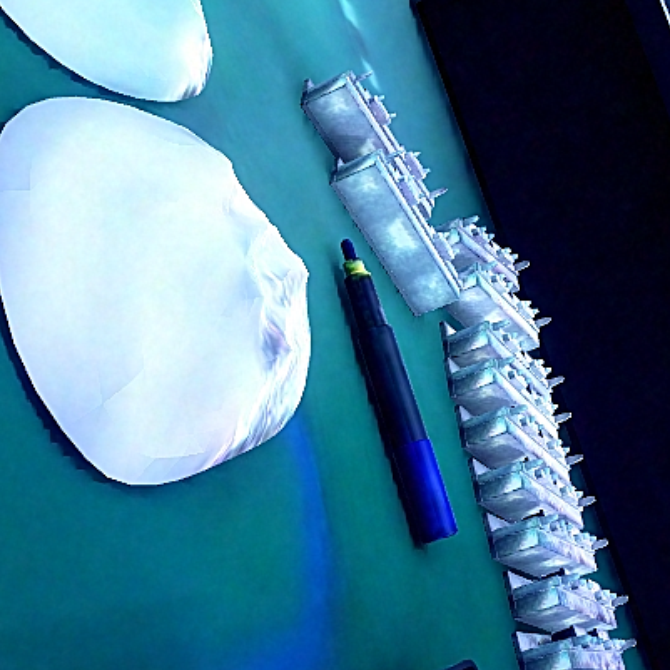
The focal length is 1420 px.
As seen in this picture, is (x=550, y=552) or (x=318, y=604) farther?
(x=550, y=552)

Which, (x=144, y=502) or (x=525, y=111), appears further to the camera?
(x=525, y=111)

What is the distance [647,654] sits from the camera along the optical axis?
0.877 meters

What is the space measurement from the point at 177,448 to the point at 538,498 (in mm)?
311

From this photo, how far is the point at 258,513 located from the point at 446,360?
25.2 cm

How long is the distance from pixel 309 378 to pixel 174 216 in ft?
0.436

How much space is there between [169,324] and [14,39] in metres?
0.108

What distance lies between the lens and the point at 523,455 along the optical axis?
726 mm

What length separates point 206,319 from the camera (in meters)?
0.464

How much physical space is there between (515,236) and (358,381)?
308mm

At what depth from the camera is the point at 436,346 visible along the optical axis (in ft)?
2.395

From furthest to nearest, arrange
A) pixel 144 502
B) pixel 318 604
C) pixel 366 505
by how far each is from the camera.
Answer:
pixel 366 505, pixel 318 604, pixel 144 502

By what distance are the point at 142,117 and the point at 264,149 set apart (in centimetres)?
12.5

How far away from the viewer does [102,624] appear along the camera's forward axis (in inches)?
15.62

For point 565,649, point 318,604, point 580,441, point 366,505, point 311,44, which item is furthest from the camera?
point 580,441

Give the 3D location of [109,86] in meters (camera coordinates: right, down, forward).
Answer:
(-0.080, -0.088, 0.501)

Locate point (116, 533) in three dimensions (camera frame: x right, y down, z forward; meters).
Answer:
(-0.063, 0.057, 0.417)

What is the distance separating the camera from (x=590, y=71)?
88.0cm

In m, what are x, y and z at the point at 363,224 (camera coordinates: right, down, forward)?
(0.014, -0.054, 0.685)

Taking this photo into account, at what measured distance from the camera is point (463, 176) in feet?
2.933

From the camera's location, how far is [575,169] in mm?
883

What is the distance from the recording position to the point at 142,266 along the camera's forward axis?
0.444 metres
